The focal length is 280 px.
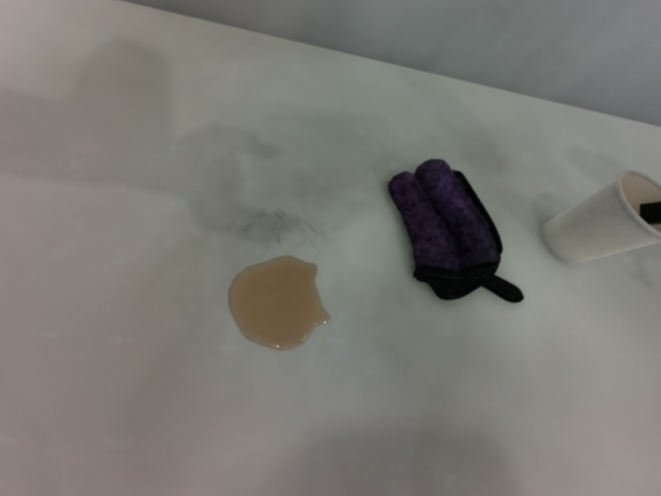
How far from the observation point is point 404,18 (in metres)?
0.346

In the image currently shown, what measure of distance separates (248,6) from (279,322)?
1.168 ft

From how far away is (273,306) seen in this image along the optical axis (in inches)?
7.99

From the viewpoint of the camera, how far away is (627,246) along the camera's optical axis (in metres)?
0.257

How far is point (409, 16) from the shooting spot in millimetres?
344

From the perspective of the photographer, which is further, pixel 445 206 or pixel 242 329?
pixel 445 206

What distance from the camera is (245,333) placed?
0.625 feet

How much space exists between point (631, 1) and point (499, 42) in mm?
144

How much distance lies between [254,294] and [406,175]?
0.563 ft

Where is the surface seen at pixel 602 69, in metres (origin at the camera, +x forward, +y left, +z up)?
(0.429, -0.403, 0.264)

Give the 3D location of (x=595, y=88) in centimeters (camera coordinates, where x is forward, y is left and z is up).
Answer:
(45.8, -42.0, 25.2)

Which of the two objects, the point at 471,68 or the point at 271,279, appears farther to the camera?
the point at 471,68

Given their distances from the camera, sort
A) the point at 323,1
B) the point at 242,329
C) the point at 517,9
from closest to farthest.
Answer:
1. the point at 242,329
2. the point at 323,1
3. the point at 517,9

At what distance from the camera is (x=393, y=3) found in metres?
0.331

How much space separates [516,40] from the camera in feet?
1.249

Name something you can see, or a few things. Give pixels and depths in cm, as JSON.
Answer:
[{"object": "white cup", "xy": [616, 224], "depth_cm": 24.8}]

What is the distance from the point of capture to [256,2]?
318 millimetres

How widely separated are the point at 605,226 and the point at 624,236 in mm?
15
